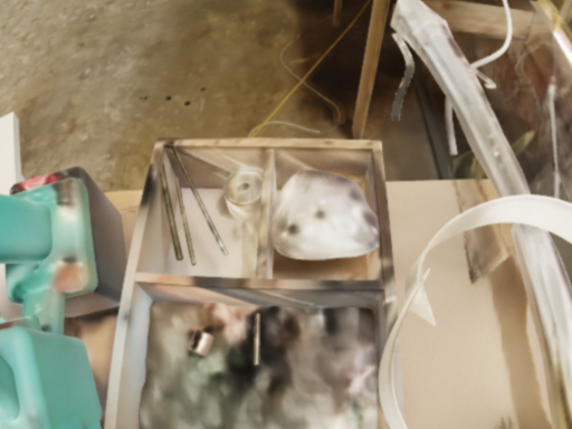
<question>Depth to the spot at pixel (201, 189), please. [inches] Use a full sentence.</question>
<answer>Looking through the camera, the spot at pixel (201, 189) is about 17in away.</answer>
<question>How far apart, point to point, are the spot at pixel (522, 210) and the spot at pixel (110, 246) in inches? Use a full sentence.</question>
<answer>The spot at pixel (110, 246) lies at a distance from the spot at pixel (522, 210) of about 14in.</answer>
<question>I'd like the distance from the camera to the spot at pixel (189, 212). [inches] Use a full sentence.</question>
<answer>By my estimate, the spot at pixel (189, 212) is 17in from the camera.</answer>
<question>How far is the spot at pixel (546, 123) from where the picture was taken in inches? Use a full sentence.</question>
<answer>In this image, the depth of the spot at pixel (546, 123) is roughly 38in.</answer>
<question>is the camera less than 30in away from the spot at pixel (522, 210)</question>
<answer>Yes</answer>
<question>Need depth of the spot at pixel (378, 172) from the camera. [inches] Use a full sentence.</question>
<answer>The z-distance from the camera to the spot at pixel (378, 172) is 14in.</answer>
